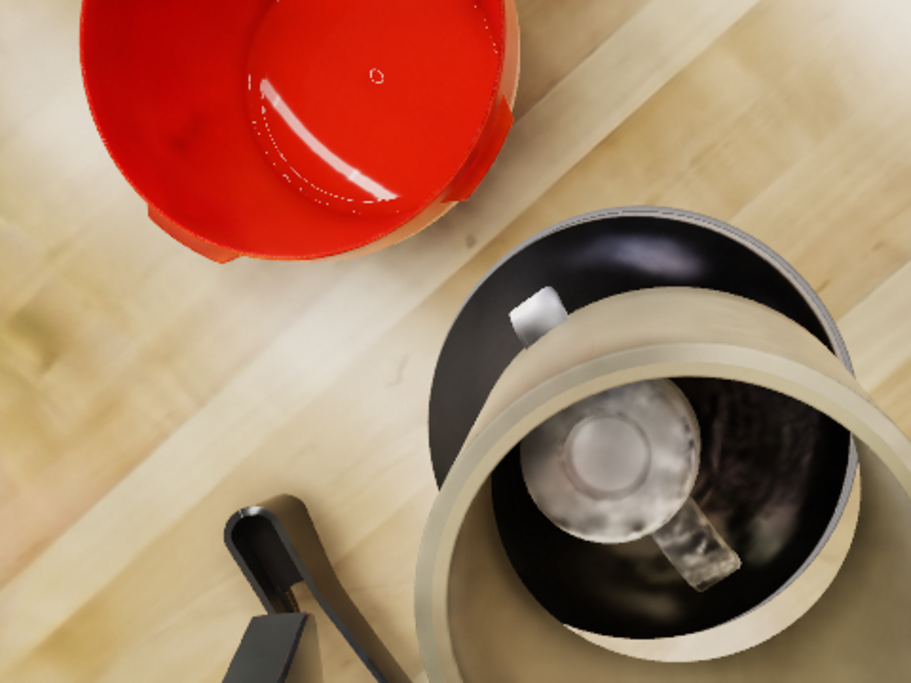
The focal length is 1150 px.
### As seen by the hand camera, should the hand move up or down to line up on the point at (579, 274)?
Up.

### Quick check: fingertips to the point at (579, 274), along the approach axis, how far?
5.0 centimetres.

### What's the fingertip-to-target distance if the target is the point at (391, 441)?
30.6 centimetres.

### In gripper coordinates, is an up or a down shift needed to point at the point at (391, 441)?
Down.

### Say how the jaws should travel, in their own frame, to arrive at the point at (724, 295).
Right by 0.7 centimetres / up by 2.9 centimetres / forward by 4.1 centimetres.

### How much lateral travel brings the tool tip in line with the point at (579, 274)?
Left by 1.4 centimetres.

